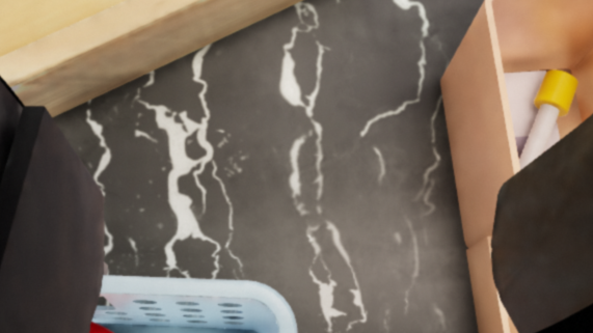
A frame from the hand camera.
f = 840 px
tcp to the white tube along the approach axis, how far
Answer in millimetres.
About 232 millimetres, forward only.
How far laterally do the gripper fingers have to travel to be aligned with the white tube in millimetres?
125 millimetres to the right, roughly.
